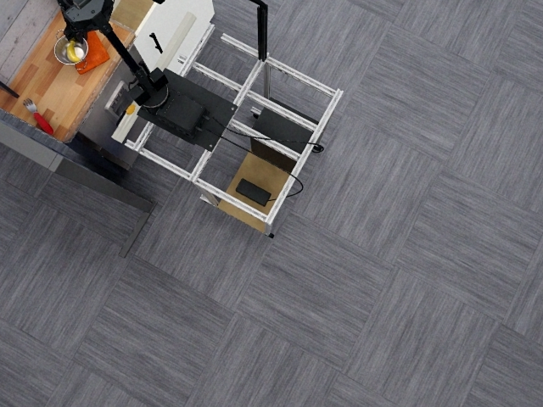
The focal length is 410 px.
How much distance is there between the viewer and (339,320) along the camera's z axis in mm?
1739

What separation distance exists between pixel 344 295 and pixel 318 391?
0.40 meters

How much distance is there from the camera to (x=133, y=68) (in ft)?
3.34

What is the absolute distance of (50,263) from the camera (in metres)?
1.75

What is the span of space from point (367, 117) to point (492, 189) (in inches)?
24.70

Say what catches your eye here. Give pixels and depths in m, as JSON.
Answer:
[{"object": "silver wok", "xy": [60, 52], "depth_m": 1.209}, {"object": "fork", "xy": [37, 116], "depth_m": 1.210}]

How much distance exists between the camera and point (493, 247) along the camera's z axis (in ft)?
5.89

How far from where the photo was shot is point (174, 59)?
174.6cm

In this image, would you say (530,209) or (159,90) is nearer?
(159,90)

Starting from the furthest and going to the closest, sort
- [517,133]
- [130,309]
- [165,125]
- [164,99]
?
1. [517,133]
2. [130,309]
3. [165,125]
4. [164,99]

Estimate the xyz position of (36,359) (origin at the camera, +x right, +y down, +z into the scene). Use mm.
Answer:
(-981, 651, 1691)

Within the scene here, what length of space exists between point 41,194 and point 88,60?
81.5 cm

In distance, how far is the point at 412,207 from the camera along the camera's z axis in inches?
71.43

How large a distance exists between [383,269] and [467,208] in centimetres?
45.6

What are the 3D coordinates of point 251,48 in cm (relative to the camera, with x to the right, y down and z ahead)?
(-6.3, -48.3, 128.3)

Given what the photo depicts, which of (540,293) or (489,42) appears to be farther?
(489,42)

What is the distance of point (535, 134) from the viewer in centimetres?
187.2

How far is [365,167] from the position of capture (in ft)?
6.02
